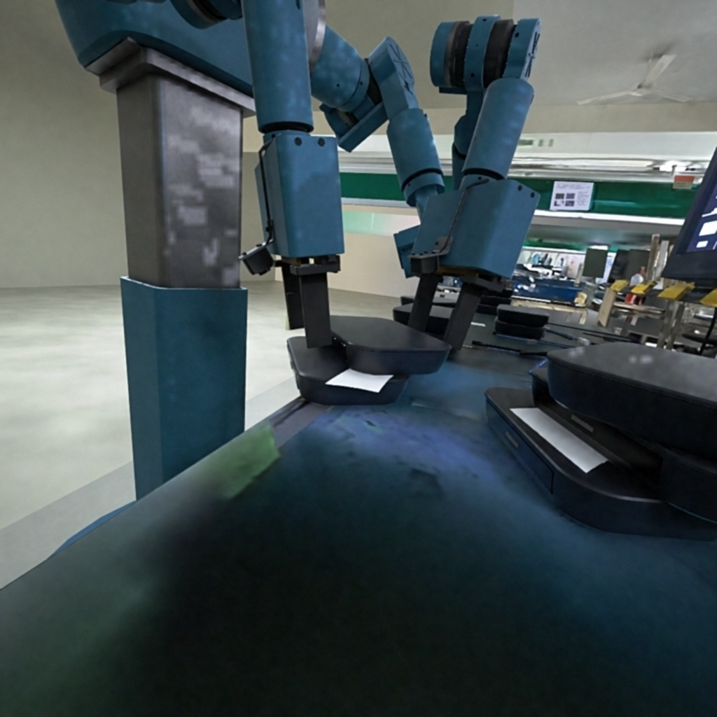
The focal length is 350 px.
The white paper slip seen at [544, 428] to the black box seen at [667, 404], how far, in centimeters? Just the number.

8.9

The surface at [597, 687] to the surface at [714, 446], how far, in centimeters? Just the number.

11.2

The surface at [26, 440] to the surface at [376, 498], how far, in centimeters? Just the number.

197.2

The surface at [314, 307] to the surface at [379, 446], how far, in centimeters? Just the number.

13.6

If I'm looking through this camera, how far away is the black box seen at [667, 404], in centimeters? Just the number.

16.5

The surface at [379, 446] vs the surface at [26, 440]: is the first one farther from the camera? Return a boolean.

false

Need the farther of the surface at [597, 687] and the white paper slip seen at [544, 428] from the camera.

white paper slip seen at [544, 428]

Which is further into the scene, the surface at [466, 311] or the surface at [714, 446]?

surface at [466, 311]

